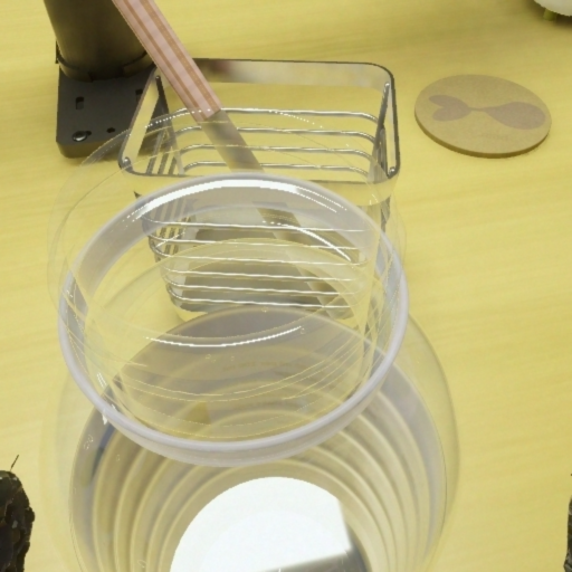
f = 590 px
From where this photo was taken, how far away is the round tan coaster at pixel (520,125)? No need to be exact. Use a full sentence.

Along the camera's viewing axis, the round tan coaster at pixel (520,125) is 0.39 m out.

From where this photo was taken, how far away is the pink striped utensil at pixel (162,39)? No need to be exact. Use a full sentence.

Along the camera's viewing axis, the pink striped utensil at pixel (162,39) is 0.24 m out.

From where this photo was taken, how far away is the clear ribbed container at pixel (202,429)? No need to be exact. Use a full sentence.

Along the camera's viewing axis, the clear ribbed container at pixel (202,429) is 0.06 m out.

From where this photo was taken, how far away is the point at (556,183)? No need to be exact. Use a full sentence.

Along the camera's viewing axis, the point at (556,183) is 0.36 m out.

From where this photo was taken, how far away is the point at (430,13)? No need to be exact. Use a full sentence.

Along the camera's viewing axis, the point at (430,13) is 0.49 m out.

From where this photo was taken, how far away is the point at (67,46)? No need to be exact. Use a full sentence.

Along the camera's viewing axis, the point at (67,46) is 0.40 m out.

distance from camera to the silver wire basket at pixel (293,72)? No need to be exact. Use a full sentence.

The z-distance from the camera to the silver wire basket at pixel (293,72) is 0.26 m.

